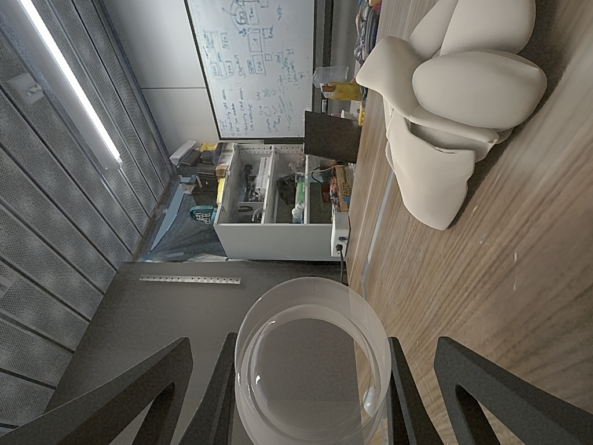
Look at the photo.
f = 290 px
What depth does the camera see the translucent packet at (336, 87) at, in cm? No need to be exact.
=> 81 centimetres
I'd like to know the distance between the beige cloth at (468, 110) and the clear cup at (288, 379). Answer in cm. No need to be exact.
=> 17 centimetres
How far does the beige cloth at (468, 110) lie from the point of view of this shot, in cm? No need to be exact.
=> 17 centimetres
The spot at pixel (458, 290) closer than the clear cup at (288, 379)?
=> No
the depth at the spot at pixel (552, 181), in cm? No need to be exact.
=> 15 centimetres
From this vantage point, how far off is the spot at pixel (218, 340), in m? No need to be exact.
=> 1.90 metres
